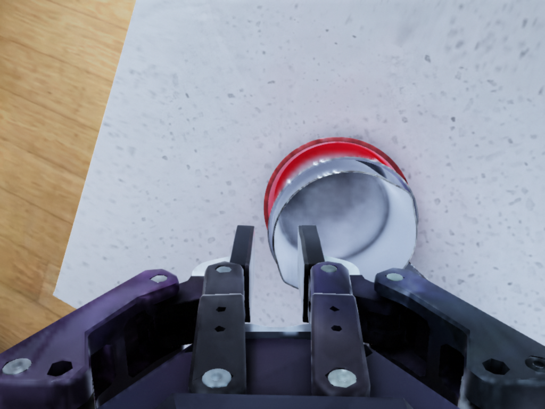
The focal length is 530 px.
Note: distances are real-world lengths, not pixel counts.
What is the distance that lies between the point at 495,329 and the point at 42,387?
0.106 meters

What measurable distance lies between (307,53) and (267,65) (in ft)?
0.071

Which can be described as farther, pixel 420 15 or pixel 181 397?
pixel 420 15

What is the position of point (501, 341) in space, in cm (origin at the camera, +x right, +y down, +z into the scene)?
(5.5, 3.3, 12.6)

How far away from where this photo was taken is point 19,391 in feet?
0.369

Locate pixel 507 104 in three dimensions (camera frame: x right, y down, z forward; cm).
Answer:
(10.4, -4.4, 23.3)

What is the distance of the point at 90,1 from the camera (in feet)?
4.482

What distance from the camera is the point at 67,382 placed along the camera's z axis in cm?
11.3

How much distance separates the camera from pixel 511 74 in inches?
9.10

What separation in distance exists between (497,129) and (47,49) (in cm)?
144.3

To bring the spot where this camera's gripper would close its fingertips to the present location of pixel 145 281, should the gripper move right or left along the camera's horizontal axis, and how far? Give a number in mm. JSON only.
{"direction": "left", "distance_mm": 39}

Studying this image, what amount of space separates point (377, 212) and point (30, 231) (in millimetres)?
1492

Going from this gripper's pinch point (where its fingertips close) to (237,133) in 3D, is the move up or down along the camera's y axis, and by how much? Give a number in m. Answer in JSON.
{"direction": "up", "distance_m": 0.055}

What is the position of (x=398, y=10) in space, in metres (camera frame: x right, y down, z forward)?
(0.059, -0.090, 0.244)

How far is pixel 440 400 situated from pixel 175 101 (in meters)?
0.222

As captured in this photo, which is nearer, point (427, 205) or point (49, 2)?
point (427, 205)

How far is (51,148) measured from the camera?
4.795 ft

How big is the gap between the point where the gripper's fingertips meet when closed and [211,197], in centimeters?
8.9

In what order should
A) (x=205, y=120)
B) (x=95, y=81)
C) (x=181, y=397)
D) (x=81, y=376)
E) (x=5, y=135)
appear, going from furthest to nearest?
(x=5, y=135), (x=95, y=81), (x=205, y=120), (x=81, y=376), (x=181, y=397)

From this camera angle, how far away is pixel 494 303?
0.244 m

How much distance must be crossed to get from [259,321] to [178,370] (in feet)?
0.549

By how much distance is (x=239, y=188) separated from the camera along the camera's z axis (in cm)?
28.2

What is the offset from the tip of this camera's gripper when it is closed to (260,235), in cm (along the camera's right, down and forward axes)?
(-0.8, -0.1, 7.2)

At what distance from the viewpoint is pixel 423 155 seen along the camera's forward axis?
0.812 feet

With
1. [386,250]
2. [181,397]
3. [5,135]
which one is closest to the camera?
[181,397]

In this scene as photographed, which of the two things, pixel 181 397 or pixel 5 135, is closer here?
pixel 181 397

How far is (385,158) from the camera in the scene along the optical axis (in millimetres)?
218
